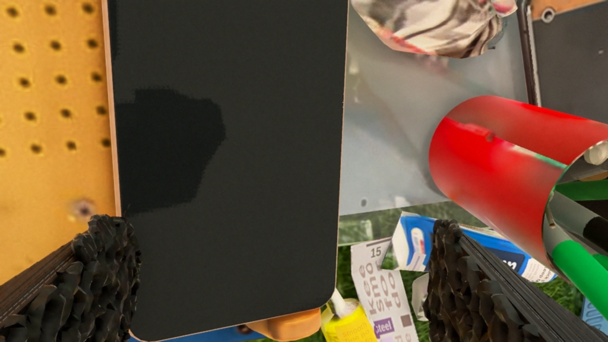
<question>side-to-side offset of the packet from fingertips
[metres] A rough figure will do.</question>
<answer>Right: 0.06 m</answer>
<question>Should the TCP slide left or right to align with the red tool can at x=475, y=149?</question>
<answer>Right</answer>
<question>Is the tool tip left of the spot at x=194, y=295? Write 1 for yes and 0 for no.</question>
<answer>0</answer>
